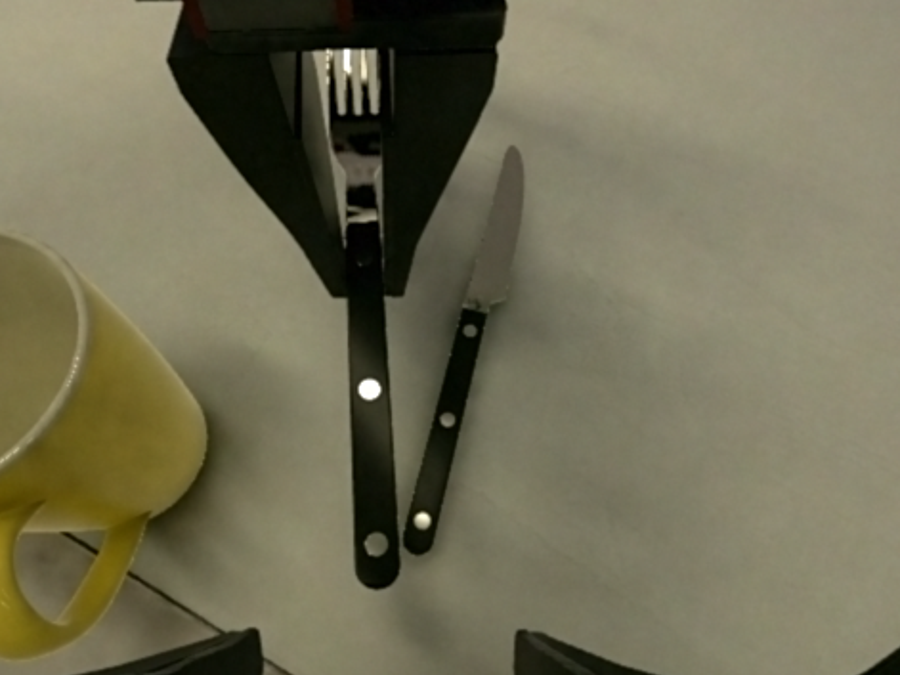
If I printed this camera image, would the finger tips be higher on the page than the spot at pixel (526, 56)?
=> No
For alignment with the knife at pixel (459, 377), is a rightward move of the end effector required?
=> Yes
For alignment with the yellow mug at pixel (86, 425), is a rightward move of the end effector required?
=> No
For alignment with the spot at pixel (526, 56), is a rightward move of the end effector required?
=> Yes
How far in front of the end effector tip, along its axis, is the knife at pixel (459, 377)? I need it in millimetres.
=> 129mm
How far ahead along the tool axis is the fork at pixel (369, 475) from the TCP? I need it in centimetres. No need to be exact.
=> 4cm
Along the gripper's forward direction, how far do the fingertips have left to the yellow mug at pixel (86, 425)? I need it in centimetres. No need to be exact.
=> 3cm
